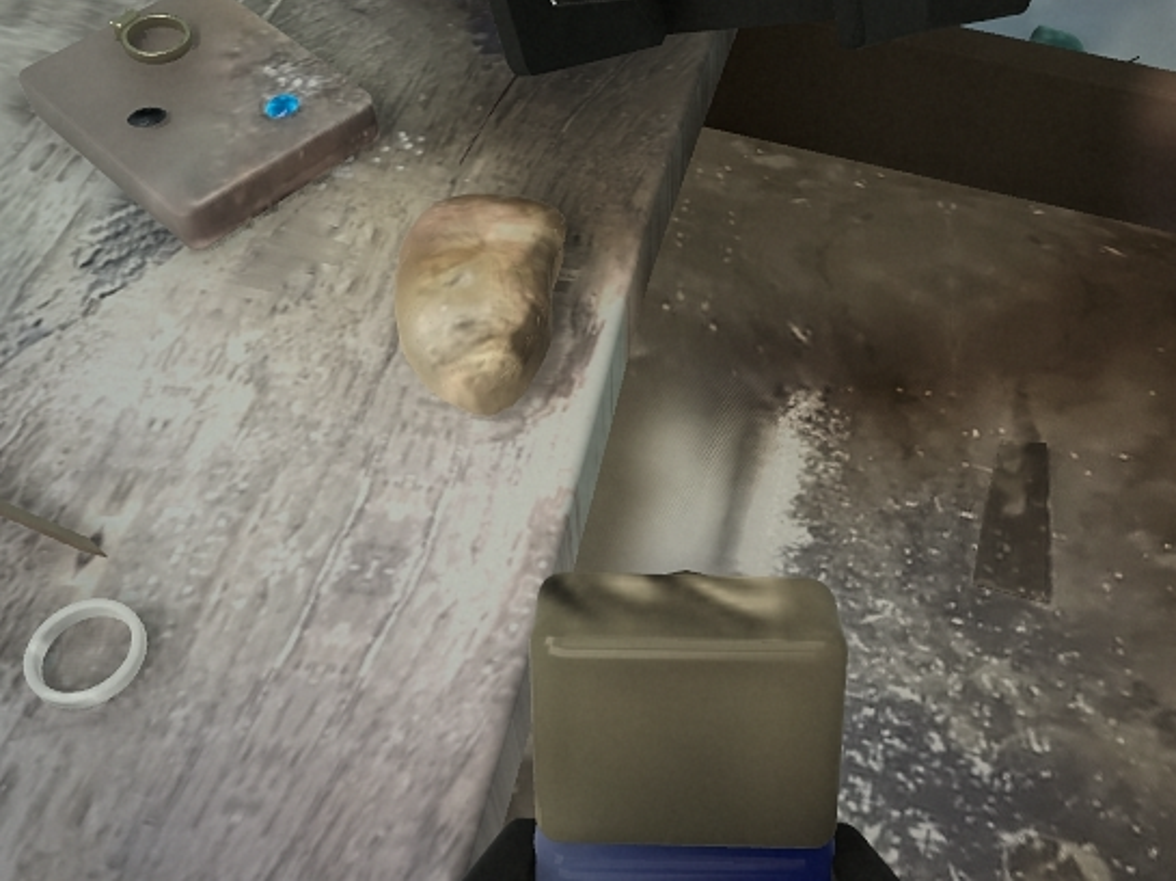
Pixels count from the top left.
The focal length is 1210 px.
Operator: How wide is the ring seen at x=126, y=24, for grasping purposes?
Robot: A grasp on the ring seen at x=126, y=24 requires a jaw opening of about 0.021 m.
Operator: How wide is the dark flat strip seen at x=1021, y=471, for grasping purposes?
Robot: A grasp on the dark flat strip seen at x=1021, y=471 requires a jaw opening of about 0.020 m.
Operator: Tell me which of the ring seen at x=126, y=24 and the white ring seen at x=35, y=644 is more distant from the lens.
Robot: Between the white ring seen at x=35, y=644 and the ring seen at x=126, y=24, the one that lies farther from the camera is the ring.
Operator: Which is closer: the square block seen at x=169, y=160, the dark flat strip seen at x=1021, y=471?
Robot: When the square block seen at x=169, y=160 and the dark flat strip seen at x=1021, y=471 are compared by distance to the camera, the closer is the square block.
